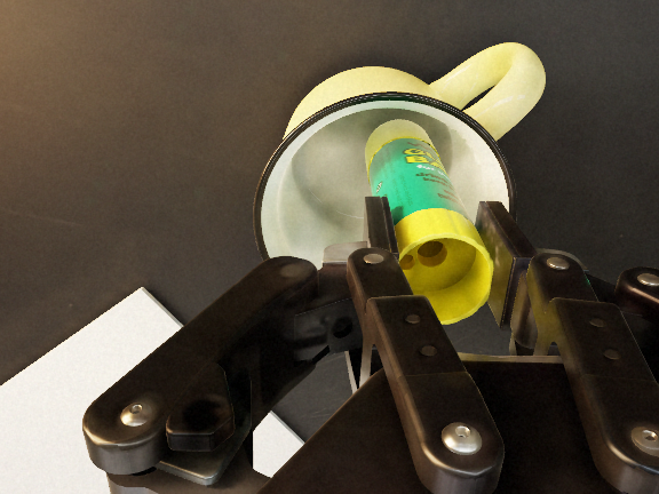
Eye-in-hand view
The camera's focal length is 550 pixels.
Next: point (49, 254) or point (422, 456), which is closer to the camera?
point (422, 456)
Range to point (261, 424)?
approx. 35.9 cm
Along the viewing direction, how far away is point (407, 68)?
approx. 26.1 cm
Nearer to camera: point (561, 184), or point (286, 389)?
point (286, 389)
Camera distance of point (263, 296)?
approx. 11.0 cm
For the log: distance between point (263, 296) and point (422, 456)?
approx. 4.8 cm
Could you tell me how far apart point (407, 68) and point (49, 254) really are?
approx. 21.6 cm
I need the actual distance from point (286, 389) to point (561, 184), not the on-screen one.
approx. 22.2 cm
